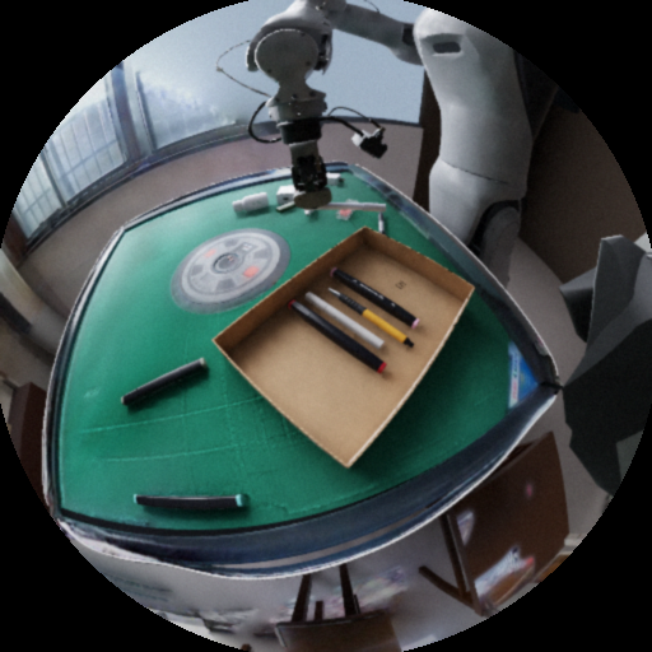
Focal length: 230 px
closest to lens, the white marker near 335,205 or the plain white pen near 350,324 ... plain white pen
the brown furniture near 479,534 camera range (cm) ... 31
depth of the black marker near 190,369 (cm) ... 26
